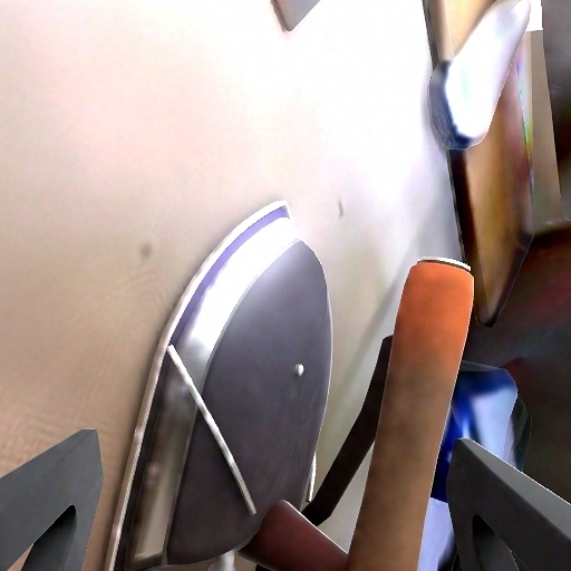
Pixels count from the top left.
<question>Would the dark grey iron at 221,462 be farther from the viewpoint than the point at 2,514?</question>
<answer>Yep.</answer>
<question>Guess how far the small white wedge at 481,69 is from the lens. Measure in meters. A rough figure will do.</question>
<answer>The small white wedge at 481,69 sits about 0.58 meters away.</answer>
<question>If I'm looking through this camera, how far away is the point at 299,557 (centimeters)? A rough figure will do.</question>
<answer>Roughly 28 centimeters.</answer>
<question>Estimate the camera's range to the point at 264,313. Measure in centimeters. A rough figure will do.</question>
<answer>I'd say 29 centimeters.</answer>
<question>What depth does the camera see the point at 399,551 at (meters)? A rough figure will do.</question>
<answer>About 0.25 meters from the camera.</answer>
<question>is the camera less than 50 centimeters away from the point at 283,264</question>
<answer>Yep.</answer>
